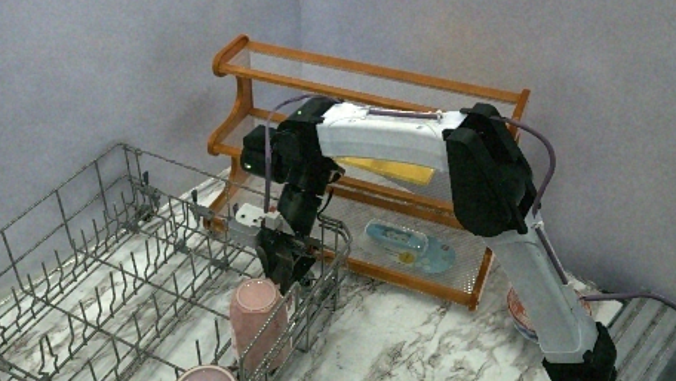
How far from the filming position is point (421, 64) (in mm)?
1238

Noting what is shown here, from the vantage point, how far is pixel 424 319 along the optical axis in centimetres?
109.1

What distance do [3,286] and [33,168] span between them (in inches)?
8.27

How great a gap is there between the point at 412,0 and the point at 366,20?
0.384ft

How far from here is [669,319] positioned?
3.624 feet

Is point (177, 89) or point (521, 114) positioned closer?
point (521, 114)

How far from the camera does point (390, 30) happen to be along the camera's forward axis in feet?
4.093

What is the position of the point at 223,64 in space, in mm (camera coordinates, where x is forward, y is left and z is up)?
(1122, 190, 208)

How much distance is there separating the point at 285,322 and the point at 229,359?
15.4 centimetres

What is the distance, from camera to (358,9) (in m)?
1.275

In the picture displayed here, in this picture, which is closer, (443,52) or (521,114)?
(521,114)

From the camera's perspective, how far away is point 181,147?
4.246ft

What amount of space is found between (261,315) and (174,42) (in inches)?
21.11

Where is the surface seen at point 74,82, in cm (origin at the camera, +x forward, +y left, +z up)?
(105.9, 41.3, 17.0)

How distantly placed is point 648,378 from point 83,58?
0.968 m

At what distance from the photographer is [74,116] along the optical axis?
1.087 metres

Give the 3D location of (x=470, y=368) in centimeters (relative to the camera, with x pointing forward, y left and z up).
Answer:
(102.1, -19.1, -25.6)

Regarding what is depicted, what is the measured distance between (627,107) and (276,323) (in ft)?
1.953

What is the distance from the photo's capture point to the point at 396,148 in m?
0.816

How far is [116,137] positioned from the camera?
1168 mm
